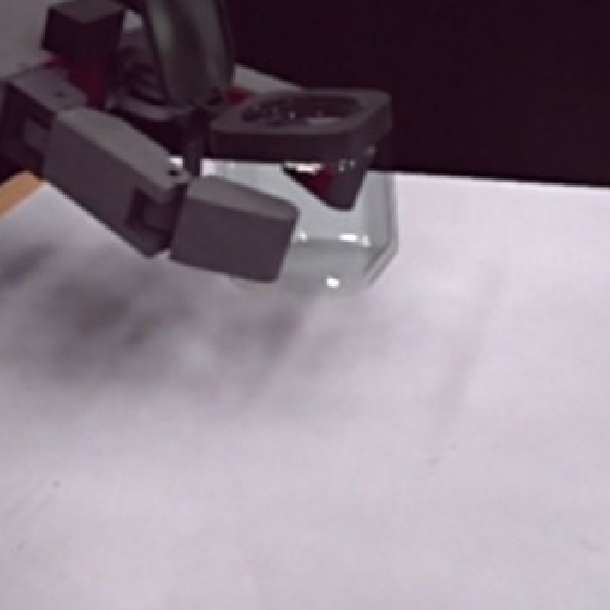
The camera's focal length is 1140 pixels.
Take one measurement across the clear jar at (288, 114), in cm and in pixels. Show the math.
Physical size ≈ 9.5 cm
Edge pixels: (183, 146), (371, 90)
Size in the image = sqrt((371 - 183)^2 + (146 - 90)^2) = 196 px
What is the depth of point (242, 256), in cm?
50.0
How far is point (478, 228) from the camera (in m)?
0.675
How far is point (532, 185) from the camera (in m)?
0.734
